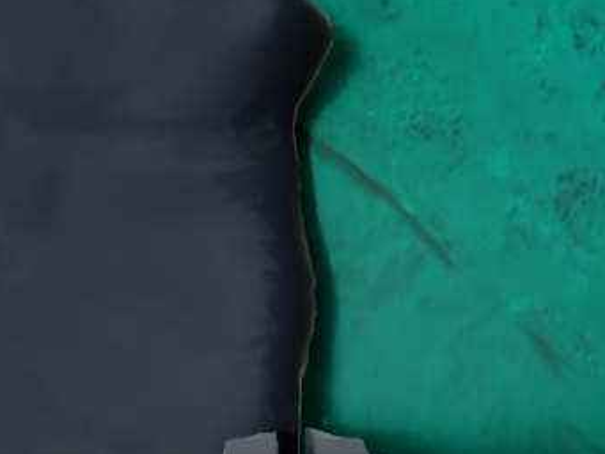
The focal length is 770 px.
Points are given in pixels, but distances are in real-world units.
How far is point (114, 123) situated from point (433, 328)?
12.0 cm

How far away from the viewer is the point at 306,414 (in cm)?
24.3

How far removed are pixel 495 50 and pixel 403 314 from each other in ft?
0.30

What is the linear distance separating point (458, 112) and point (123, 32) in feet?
0.37

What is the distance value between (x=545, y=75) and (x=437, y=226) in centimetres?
6.0

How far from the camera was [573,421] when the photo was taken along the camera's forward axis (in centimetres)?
23.3

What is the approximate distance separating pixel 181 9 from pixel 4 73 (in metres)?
0.08

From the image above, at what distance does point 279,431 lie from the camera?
0.702 feet

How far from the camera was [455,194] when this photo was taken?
0.816 ft

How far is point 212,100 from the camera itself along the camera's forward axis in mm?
234

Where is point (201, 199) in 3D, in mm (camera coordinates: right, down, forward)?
(-31, -9, 235)

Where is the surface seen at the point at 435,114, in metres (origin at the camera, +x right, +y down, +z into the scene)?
(0.043, -0.037, 0.255)

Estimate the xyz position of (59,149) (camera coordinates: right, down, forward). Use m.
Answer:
(-0.081, -0.026, 0.251)

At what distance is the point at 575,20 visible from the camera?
0.25m

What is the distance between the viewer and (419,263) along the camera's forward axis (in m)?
0.25

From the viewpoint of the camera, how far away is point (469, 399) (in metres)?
0.24

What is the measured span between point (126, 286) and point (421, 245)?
0.09m

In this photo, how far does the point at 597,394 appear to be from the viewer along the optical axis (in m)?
0.23
